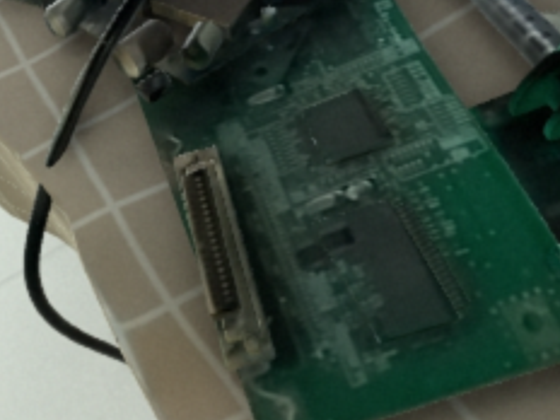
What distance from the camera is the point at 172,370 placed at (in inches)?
8.76

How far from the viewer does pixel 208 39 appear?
25.7 centimetres

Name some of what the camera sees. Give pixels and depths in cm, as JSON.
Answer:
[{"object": "green circuit board", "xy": [368, 146], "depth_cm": 25.0}, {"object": "black cable", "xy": [76, 102], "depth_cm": 26.0}]

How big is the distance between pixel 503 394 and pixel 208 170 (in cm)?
10.5

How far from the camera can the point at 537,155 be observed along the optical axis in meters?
0.252

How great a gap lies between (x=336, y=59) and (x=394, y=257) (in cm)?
7.9

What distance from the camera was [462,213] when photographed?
23.8cm

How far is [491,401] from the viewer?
22.3 centimetres

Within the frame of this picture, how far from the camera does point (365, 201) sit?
0.243 metres

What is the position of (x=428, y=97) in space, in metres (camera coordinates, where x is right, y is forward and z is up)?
(0.046, 0.259, 0.037)

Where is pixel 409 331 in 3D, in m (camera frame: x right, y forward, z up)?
(0.034, 0.220, -0.034)

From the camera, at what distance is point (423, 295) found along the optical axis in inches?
8.84

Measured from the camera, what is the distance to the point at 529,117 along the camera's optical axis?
25.9cm
